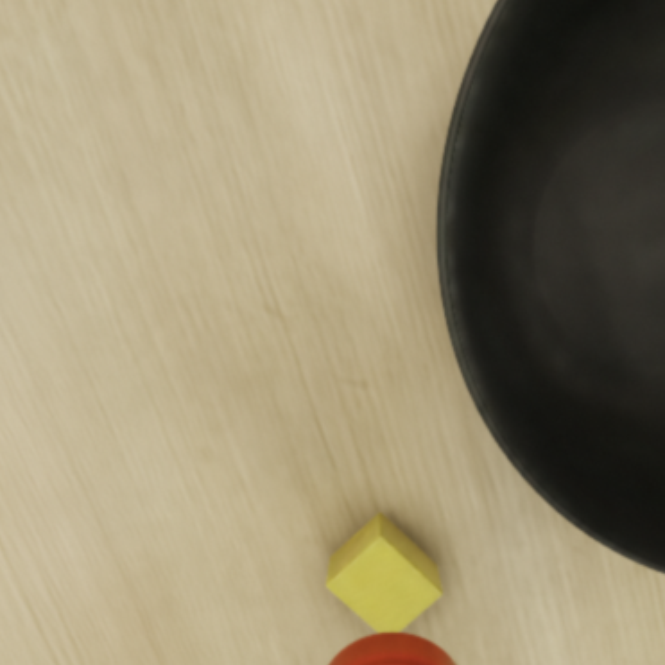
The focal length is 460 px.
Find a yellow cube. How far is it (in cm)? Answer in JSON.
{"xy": [389, 558], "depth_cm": 16.2}
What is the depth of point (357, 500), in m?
0.176
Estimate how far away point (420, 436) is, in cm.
17.2
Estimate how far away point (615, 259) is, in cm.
15.9
